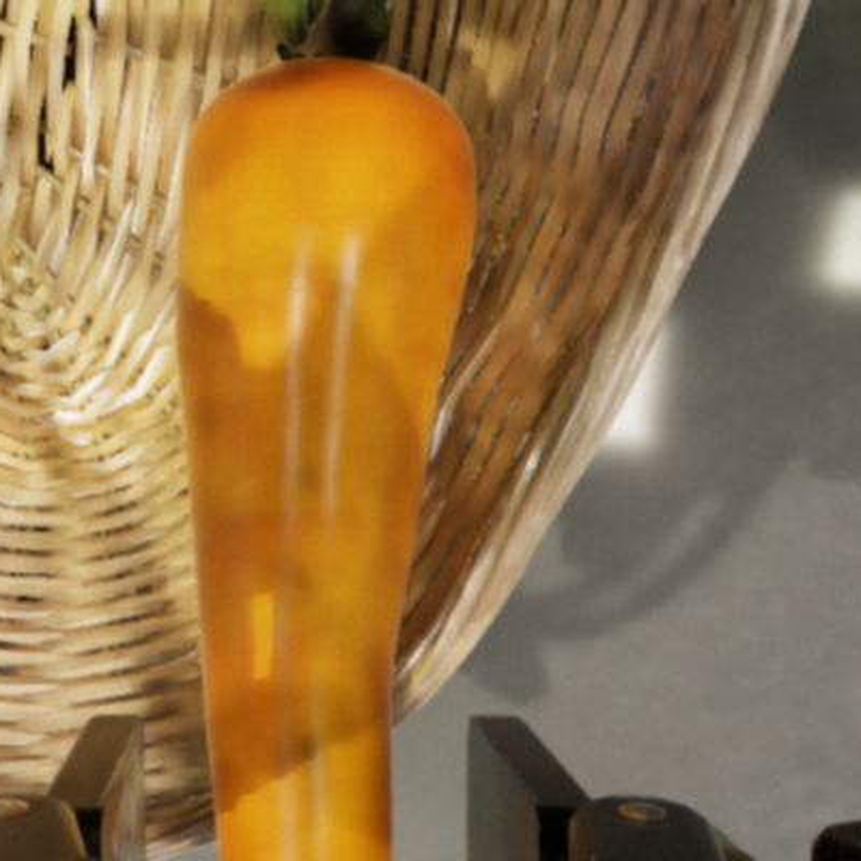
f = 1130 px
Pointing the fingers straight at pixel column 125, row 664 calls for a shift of 2.7 cm left and 0.9 cm up.
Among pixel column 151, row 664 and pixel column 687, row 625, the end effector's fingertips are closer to pixel column 151, row 664.
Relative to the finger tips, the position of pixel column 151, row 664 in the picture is higher.
